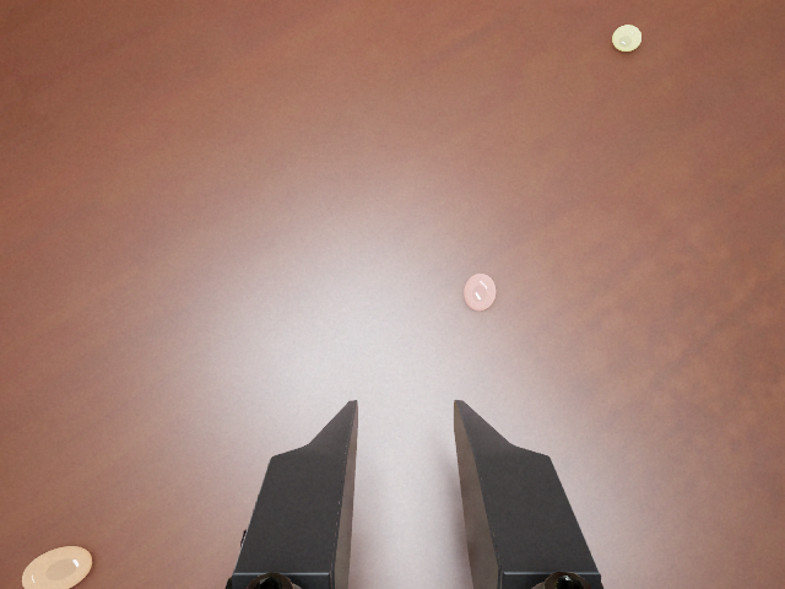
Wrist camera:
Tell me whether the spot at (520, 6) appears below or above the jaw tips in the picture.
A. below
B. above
B. above

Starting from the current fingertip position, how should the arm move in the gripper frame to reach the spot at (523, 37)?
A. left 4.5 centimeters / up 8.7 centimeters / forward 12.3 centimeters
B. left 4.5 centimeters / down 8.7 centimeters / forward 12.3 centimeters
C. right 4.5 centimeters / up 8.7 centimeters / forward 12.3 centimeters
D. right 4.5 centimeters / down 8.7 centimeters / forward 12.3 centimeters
C. right 4.5 centimeters / up 8.7 centimeters / forward 12.3 centimeters

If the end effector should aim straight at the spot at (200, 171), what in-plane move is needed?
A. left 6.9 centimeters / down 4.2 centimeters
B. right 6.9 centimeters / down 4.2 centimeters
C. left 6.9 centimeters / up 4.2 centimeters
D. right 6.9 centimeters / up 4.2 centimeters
C. left 6.9 centimeters / up 4.2 centimeters

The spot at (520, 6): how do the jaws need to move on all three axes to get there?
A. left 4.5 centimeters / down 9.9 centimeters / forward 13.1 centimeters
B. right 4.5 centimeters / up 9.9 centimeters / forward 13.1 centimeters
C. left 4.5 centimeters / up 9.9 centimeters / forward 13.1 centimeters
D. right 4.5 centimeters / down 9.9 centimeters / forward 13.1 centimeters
B. right 4.5 centimeters / up 9.9 centimeters / forward 13.1 centimeters

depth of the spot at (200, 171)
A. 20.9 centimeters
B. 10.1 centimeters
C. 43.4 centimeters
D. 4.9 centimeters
A. 20.9 centimeters

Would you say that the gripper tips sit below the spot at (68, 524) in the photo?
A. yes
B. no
B. no

